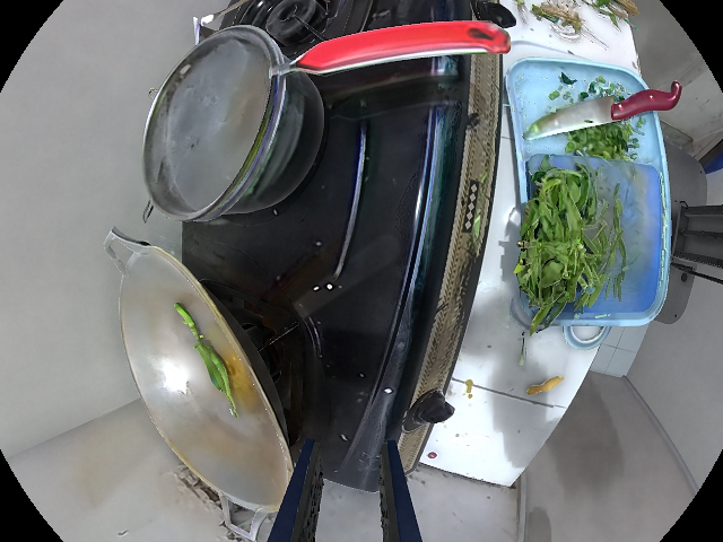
**Question:** please estimate depth for the kitchen knife at (590, 107)
A) 322 millimetres
B) 541 millimetres
C) 191 millimetres
**Answer:** C

**Question:** Is it the light blue cutting board tray at (534, 89) or the metal wok at (163, 382) that's closer to the camera?
A) the light blue cutting board tray
B) the metal wok
**Answer:** A

**Question:** Which is closest to the camera between the surface at (482, 317) and the surface at (427, 333)?
A) the surface at (427, 333)
B) the surface at (482, 317)
**Answer:** A

